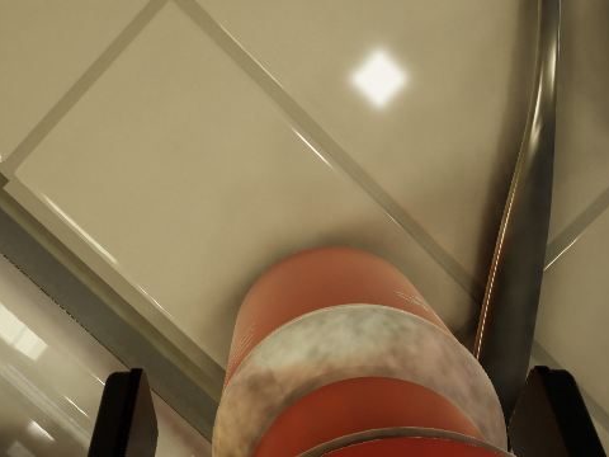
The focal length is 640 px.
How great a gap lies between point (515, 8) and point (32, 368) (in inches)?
5.59

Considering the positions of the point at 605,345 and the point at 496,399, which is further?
the point at 605,345

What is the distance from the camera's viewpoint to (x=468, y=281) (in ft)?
0.52

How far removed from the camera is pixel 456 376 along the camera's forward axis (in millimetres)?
93

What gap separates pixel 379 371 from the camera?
0.09 meters

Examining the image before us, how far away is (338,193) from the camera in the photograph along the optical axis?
0.498 ft

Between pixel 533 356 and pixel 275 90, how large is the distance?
9.1cm

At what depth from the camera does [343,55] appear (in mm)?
147

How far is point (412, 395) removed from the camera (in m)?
0.08

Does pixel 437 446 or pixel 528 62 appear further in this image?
pixel 528 62

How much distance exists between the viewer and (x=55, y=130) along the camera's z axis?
0.15 meters

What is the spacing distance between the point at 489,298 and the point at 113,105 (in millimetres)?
98

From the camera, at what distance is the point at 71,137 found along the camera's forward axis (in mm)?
148

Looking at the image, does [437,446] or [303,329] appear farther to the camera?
[303,329]

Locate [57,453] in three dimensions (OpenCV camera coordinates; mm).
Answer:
(-64, 59, 163)

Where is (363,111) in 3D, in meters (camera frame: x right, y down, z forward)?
(0.014, -0.027, 0.149)

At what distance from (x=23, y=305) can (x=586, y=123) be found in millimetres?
140

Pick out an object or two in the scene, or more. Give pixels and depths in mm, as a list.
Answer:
- utensil (501, 309): 149 mm
